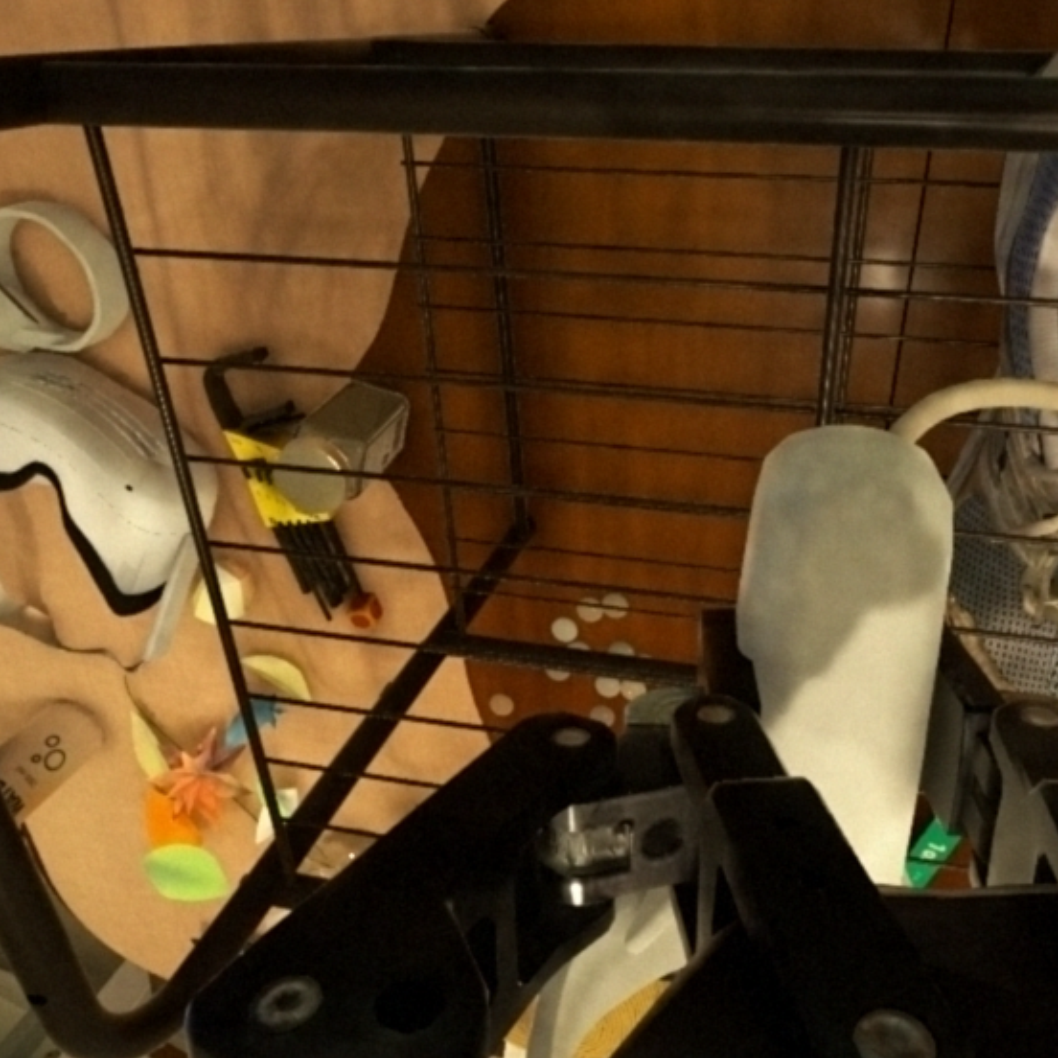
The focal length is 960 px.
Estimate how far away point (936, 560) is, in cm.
13.5
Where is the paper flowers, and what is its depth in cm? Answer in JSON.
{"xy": [173, 769], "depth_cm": 78.1}
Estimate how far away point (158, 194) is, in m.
0.58
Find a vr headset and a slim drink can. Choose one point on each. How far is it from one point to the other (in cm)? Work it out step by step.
Vr headset: at (131, 503), depth: about 59.9 cm
Slim drink can: at (43, 769), depth: about 79.2 cm
Gap in the image plane: about 27.4 cm
Depth gap = 79.2 - 59.9 = 19.3 cm
Straight-line distance = sqrt(gap in the image plane^2 + depth gap^2) = sqrt(27.4^2 + 19.3^2) = 33.5 cm
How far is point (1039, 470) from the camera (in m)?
0.29
